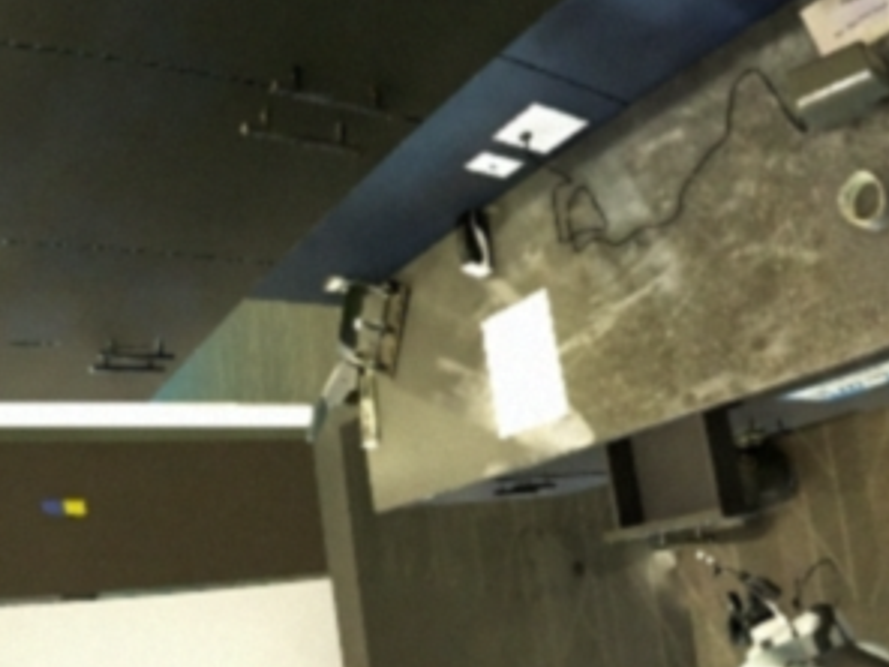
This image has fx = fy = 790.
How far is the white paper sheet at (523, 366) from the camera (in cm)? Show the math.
Actual size ≈ 28.0 cm
Opposite edges: (512, 306), (534, 426)
Size in pixels = √((534 - 512)² + (426 - 306)²) = 122 px
Depth = focal length × actual size / size in pixels = 790 × 28.0 / 122 = 181.3 cm
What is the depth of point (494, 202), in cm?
181.7
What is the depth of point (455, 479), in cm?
194.5
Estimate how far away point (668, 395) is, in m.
1.410
